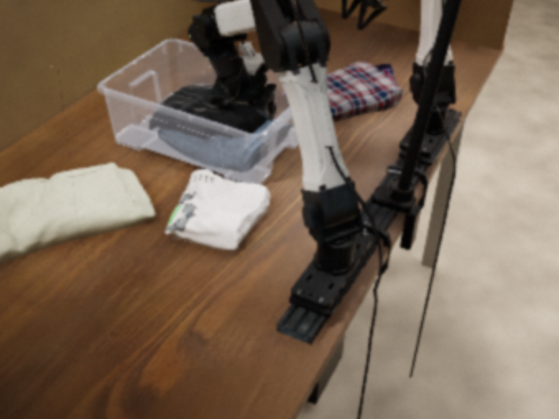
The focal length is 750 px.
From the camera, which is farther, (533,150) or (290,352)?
(533,150)

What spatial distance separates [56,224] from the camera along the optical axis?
4.372 ft

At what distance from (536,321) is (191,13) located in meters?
1.357

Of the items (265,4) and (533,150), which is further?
(533,150)

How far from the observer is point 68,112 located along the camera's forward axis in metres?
1.709

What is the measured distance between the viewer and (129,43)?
1848mm

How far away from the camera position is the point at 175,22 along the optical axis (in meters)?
2.006

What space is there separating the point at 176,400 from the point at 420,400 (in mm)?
1090

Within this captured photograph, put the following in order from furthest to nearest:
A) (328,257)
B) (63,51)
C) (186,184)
1. (63,51)
2. (186,184)
3. (328,257)

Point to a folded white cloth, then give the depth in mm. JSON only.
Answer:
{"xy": [224, 216], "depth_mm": 1374}

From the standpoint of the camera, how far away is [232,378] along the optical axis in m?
1.127

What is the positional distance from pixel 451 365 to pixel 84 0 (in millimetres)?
1360

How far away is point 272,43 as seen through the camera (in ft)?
3.703

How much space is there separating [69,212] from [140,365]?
0.348 metres

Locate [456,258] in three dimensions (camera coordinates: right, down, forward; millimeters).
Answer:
(584, 163, 2475)

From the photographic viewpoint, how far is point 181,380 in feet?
3.682

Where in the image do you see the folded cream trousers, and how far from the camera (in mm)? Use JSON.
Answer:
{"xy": [99, 197], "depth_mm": 1405}

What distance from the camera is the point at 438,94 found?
1.589 m

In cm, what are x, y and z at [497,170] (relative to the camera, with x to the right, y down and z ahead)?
(84.2, -15.3, 289.0)
